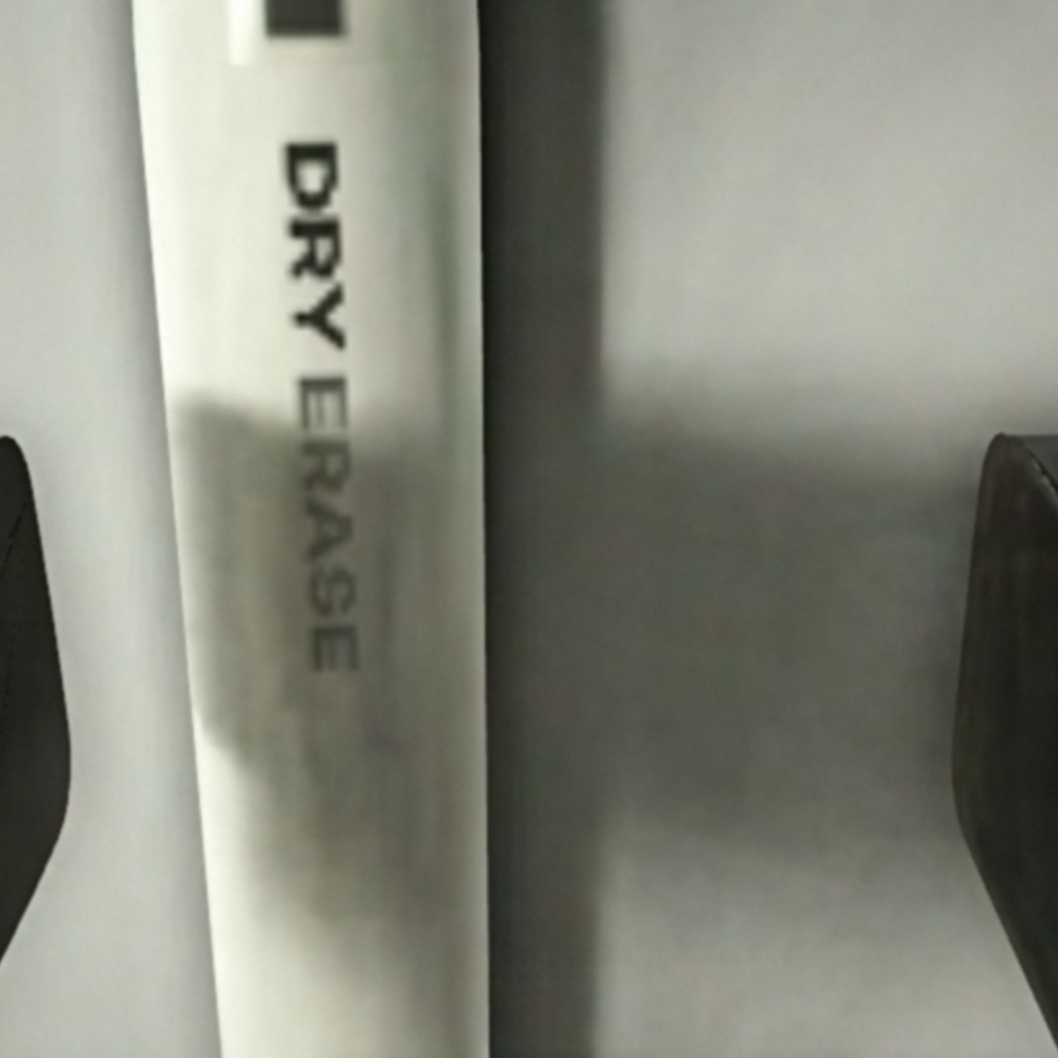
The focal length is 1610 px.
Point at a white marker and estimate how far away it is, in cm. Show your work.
Position in the image: (319, 663)
Edges: (174, 497), (482, 491)
Span in pixels = √((482 - 174)² + (497 - 491)²) = 308 px
True span ≈ 1.8 cm
Depth = focal length · true span / span in pixels = 1610 · 1.8 / 308 = 9.4 cm
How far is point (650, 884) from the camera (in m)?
0.12
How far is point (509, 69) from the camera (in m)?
0.10
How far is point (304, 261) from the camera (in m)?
0.08
